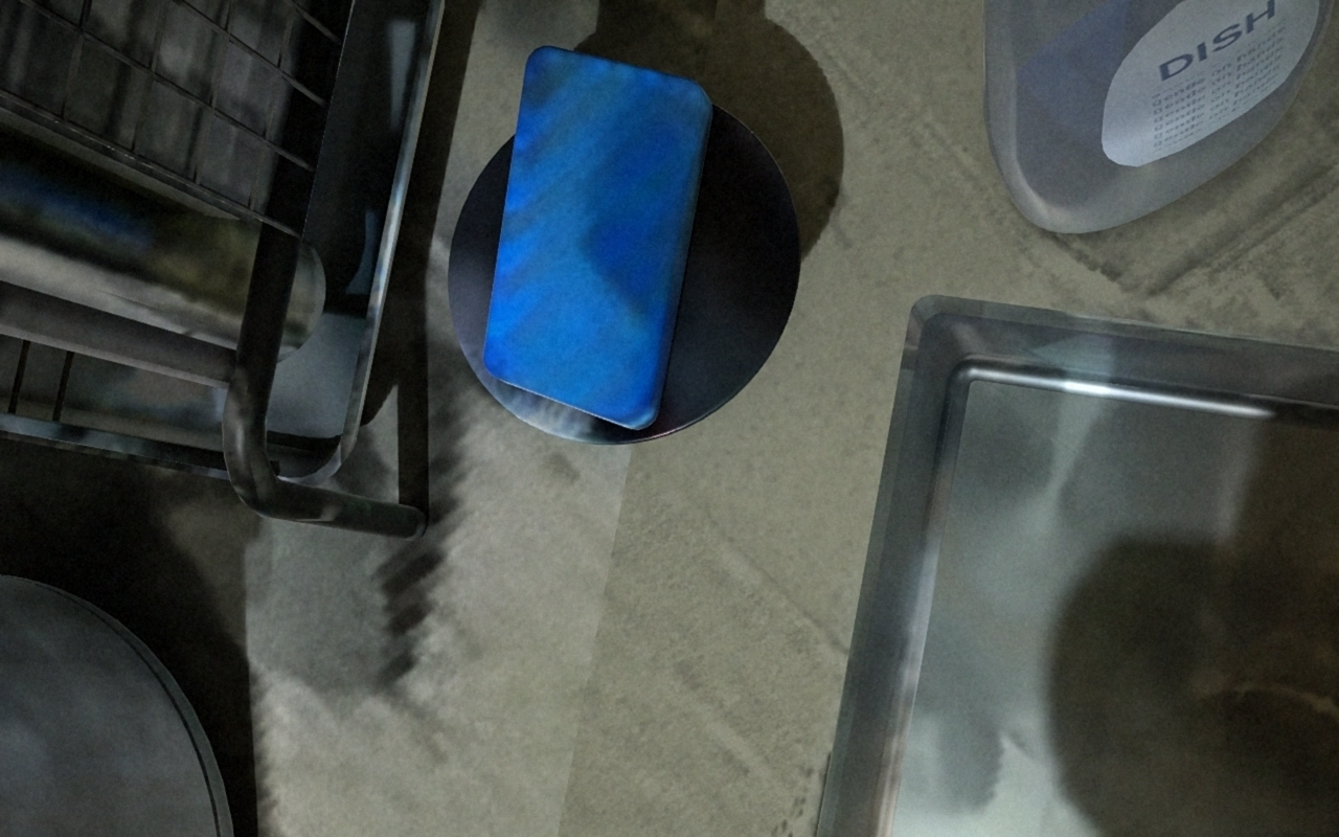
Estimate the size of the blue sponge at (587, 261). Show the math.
Physical size ≈ 12.4 cm
Opposite edges: (562, 403), (624, 62)
Size in pixels = √((624 - 562)² + (403 - 62)²) = 347 px
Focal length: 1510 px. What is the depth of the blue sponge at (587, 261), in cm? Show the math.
Depth = focal length × physical size / size in pixels = 1510 × 12.4 / 347 = 54.0 cm
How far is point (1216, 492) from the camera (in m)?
0.693
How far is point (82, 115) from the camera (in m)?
0.414
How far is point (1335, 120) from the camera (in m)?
0.553
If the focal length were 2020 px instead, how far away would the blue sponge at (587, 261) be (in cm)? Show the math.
Depth = focal length × physical size / size in pixels = 2020 × 12.4 / 347 = 72.2 cm
